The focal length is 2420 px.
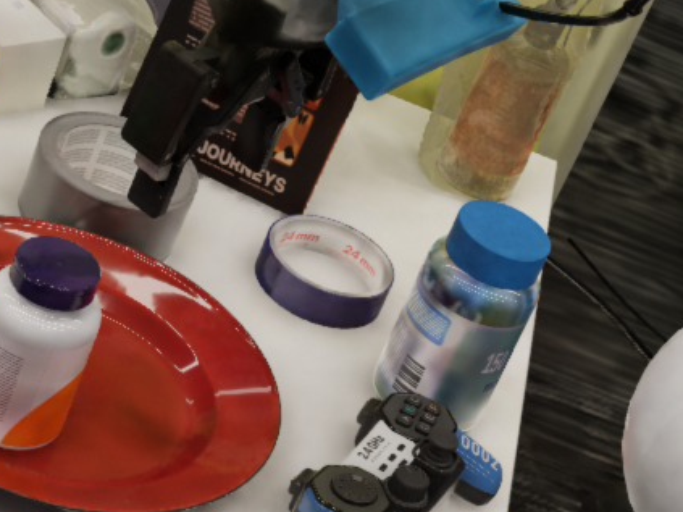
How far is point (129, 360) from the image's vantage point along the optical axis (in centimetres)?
142.2

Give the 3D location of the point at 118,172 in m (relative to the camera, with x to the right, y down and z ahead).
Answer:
(-0.143, -0.054, 1.558)

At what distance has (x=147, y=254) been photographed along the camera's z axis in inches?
59.06

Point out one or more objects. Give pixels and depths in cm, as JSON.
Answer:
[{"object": "small tape roll", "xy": [278, 235], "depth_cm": 156.4}, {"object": "white bottle", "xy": [18, 338], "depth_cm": 127.4}]

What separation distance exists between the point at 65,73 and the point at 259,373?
305 mm

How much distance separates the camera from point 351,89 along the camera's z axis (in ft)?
5.246

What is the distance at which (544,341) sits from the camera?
3.044 meters

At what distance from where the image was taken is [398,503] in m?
1.347

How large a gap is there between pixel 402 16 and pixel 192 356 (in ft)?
1.102

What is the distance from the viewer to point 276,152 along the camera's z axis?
63.39 inches

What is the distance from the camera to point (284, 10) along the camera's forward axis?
1.200 m

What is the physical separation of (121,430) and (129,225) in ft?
0.528

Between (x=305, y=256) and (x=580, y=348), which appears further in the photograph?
(x=580, y=348)

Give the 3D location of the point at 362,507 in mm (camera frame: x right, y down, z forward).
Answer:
(12, 139, 1333)

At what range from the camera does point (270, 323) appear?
1510 millimetres

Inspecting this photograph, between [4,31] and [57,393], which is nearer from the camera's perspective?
[57,393]

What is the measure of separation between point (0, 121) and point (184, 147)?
387 mm

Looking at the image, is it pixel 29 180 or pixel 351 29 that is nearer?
pixel 351 29
